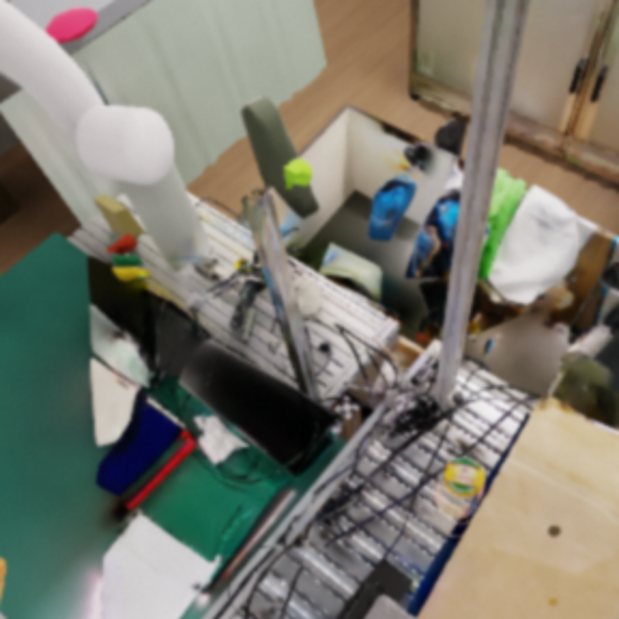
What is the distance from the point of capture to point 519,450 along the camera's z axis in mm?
1075

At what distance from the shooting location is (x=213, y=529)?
1127mm

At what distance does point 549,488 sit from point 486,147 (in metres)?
0.669

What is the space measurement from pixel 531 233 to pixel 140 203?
1.055 meters

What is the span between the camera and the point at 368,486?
1.095 m

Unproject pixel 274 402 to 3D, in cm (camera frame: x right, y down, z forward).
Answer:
(-6.3, 19.4, 117.0)

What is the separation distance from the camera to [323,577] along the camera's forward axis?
100.9 centimetres

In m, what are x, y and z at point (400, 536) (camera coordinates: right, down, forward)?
(0.168, 0.410, 1.004)

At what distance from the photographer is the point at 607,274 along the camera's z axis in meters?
1.317

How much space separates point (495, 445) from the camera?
3.638 ft

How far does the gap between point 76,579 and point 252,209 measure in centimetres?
80.4

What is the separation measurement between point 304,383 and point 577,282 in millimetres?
1085

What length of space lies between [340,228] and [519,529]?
4.554 ft

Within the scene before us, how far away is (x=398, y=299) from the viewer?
197.9 cm

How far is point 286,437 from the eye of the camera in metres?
1.137

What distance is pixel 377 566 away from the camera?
38.87 inches

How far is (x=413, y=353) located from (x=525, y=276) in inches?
20.81

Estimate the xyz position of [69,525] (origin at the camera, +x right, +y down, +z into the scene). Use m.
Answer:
(-0.468, 0.437, 1.172)
